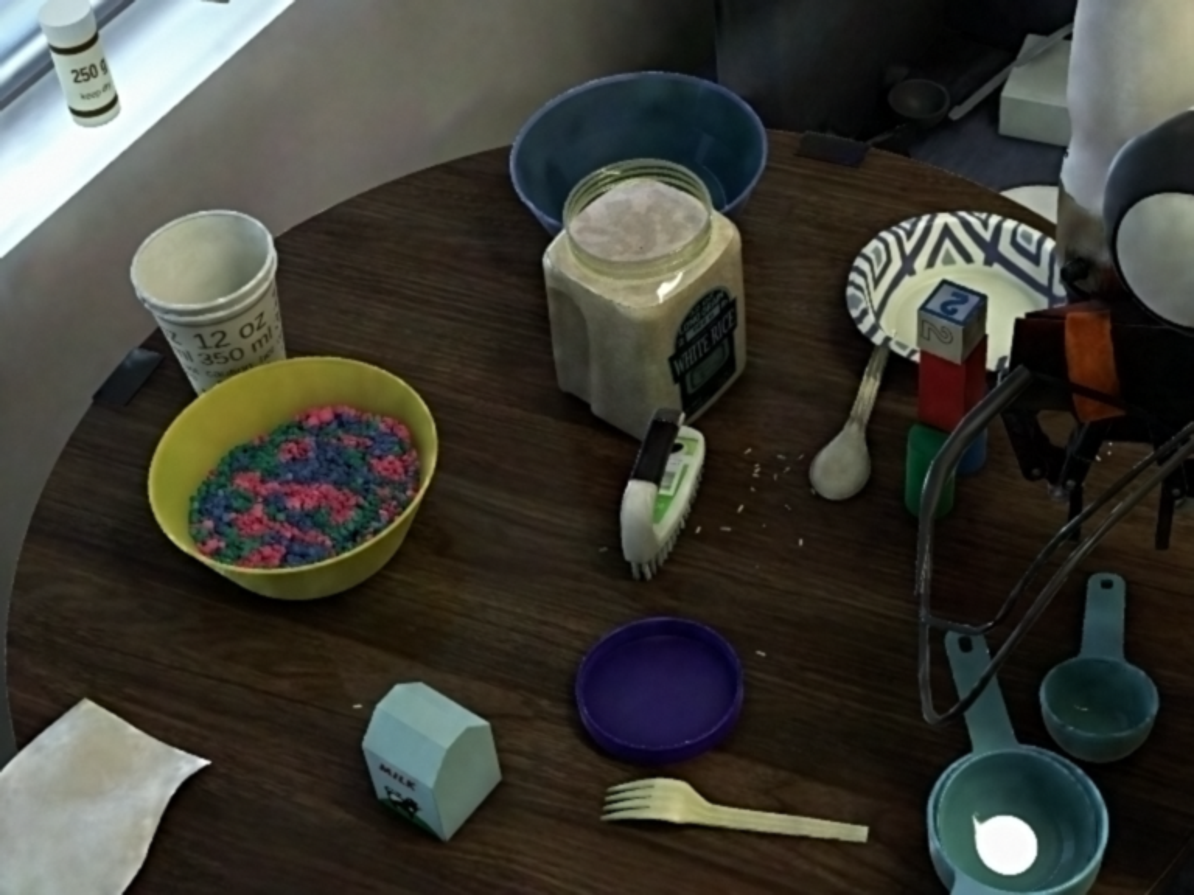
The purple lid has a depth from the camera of 121 centimetres.
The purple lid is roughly 10 centimetres across.
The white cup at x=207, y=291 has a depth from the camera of 138 centimetres.
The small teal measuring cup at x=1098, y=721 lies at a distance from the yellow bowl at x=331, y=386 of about 51 centimetres.
